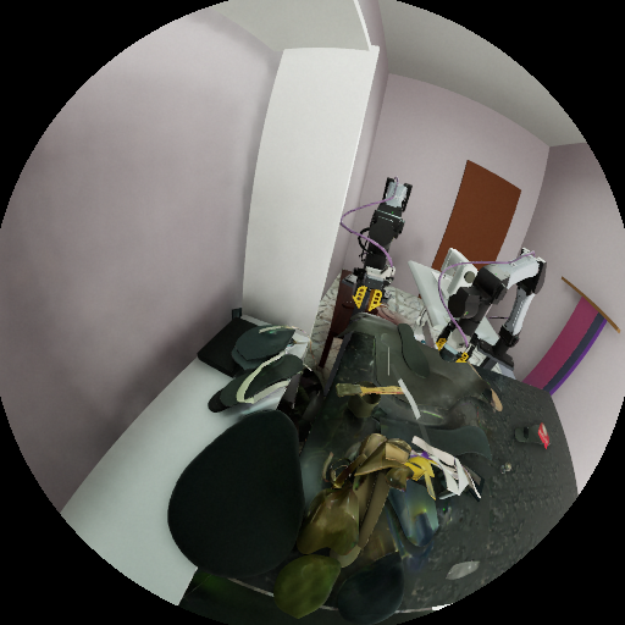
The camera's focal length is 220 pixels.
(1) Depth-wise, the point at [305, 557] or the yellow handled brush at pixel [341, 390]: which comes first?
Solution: the point at [305, 557]
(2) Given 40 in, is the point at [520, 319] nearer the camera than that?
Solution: yes
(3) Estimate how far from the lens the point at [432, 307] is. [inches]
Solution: 44.8 in
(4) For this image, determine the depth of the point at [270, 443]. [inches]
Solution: 12.1 in
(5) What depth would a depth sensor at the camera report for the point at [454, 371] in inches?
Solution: 23.6 in
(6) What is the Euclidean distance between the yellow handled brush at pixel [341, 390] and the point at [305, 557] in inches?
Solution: 12.4 in
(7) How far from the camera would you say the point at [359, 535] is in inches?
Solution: 8.8 in
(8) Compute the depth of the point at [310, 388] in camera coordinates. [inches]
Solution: 30.5 in
